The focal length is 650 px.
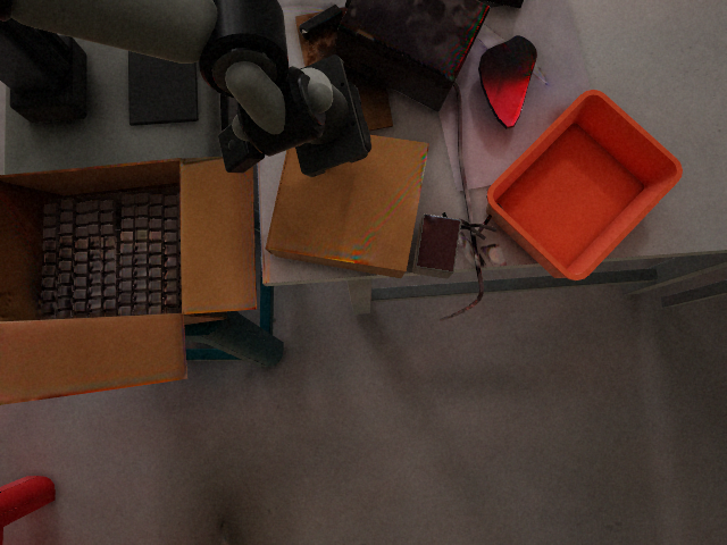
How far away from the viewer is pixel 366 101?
0.790 m

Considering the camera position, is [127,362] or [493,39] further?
[127,362]

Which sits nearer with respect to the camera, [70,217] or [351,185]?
[351,185]

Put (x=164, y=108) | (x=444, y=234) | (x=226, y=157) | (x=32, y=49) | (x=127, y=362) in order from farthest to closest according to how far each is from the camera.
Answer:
(x=164, y=108)
(x=32, y=49)
(x=127, y=362)
(x=444, y=234)
(x=226, y=157)

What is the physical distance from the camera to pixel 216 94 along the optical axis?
56.88 inches

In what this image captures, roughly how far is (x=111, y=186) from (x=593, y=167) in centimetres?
75.2

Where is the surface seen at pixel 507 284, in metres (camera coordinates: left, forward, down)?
(-0.299, 1.343, 0.025)

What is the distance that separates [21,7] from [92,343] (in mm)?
584

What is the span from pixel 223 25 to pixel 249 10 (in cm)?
2.2

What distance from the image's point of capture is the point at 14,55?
1.177 m

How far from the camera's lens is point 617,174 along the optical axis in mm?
773

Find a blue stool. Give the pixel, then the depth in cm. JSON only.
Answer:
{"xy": [244, 342], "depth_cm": 122.9}

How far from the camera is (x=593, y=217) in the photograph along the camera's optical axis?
2.513 ft

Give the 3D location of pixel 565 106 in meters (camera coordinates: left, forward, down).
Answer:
(-0.247, 0.790, -0.204)

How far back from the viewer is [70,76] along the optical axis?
1.339 metres

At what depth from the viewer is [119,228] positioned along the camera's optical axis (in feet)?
3.360

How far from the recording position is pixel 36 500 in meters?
1.402

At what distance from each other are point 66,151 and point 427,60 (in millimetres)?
989

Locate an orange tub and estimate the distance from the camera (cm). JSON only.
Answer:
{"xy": [570, 223], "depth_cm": 76.5}
